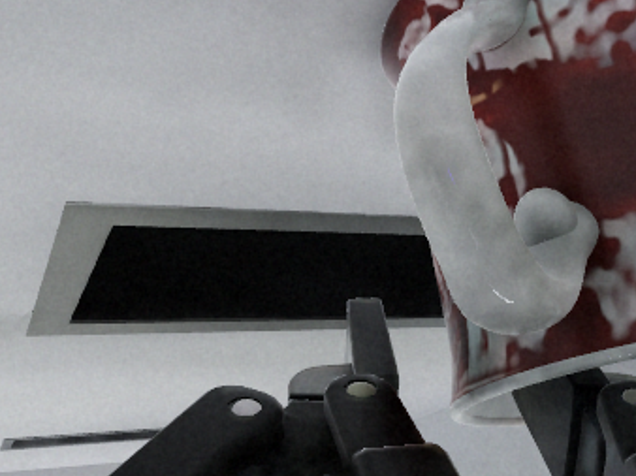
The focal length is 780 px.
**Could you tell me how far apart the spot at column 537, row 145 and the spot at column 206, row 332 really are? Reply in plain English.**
The distance from the spot at column 537, row 145 to the spot at column 206, row 332 is 12.3 inches.

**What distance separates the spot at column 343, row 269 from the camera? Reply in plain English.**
The depth of the spot at column 343, row 269 is 18.2 inches.

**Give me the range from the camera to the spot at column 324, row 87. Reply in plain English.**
The camera sees the spot at column 324, row 87 at a depth of 8.4 inches.

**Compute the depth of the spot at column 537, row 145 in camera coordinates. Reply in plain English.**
Relative to the camera, the spot at column 537, row 145 sits at a depth of 5.7 inches.

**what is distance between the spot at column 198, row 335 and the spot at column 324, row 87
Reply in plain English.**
Taking depth into account, the spot at column 198, row 335 and the spot at column 324, row 87 are 10.2 inches apart.

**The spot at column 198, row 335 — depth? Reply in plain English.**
The distance between the camera and the spot at column 198, row 335 comes out to 17.4 inches.

